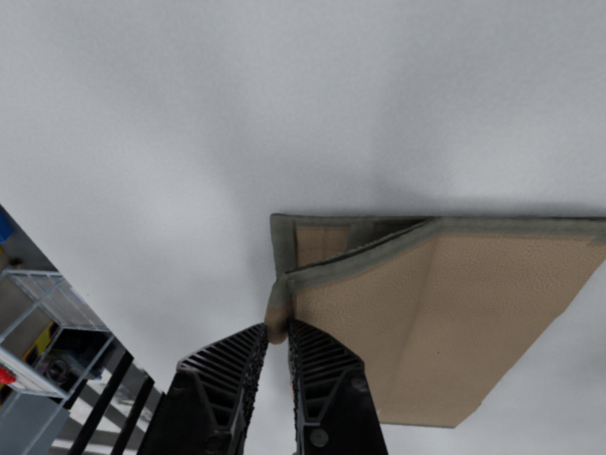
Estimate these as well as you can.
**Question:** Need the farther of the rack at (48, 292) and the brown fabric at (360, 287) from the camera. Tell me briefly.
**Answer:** It's the rack.

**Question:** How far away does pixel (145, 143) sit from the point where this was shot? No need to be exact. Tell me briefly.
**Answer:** The depth is 7 inches.

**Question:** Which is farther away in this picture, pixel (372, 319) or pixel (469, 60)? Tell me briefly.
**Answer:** Pixel (372, 319), it's more distant.

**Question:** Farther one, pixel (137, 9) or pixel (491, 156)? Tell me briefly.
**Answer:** Pixel (491, 156).

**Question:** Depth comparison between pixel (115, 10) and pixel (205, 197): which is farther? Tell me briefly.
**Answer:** pixel (205, 197)

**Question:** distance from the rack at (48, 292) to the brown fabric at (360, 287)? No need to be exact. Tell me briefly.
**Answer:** roughly 71 inches

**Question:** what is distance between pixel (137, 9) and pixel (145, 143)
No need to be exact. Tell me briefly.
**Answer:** About 3 inches, straight-line.

